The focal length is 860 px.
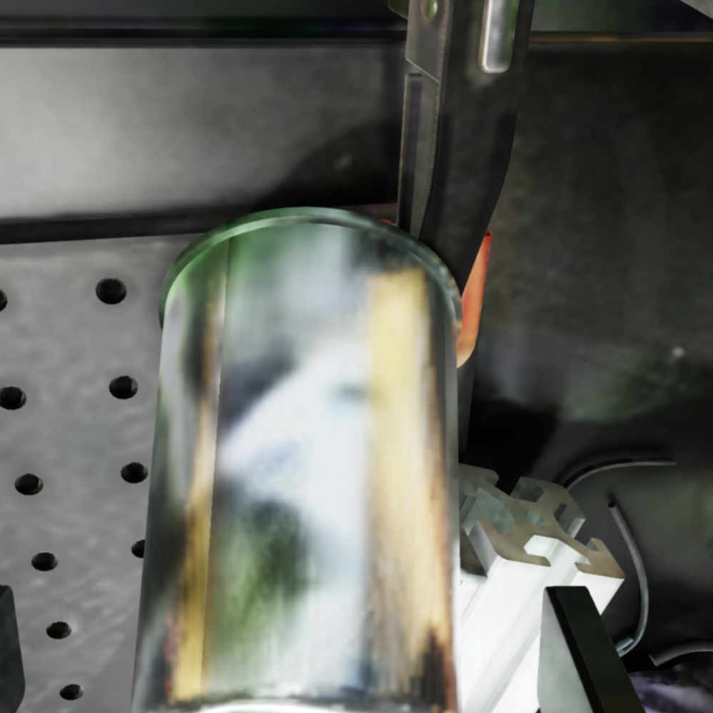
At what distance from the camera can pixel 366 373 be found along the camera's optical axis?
0.148 meters

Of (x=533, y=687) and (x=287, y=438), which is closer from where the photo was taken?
(x=287, y=438)

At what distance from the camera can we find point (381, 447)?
0.141 m

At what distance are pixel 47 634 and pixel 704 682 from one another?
22.6 centimetres

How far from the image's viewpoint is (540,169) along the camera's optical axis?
0.215m

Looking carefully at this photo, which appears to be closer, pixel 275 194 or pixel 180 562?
pixel 180 562

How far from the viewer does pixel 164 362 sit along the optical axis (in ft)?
0.548

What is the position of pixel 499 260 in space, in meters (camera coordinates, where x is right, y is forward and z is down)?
(0.037, 0.226, -0.025)

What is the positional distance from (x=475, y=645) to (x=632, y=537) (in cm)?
8.9

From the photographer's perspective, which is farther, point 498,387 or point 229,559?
point 498,387

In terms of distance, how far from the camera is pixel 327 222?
16.5 cm

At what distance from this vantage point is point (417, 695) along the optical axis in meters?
0.122

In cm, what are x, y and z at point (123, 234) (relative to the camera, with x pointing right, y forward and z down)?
(-5.1, 18.9, -2.7)

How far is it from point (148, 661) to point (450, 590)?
4.8cm

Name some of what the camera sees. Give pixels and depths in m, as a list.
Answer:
- metallic cylinder [277, 511]: 0.131 m

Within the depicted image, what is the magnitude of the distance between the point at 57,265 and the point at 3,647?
84mm

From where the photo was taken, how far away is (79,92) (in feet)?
0.599

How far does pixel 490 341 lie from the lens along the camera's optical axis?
23.8 centimetres
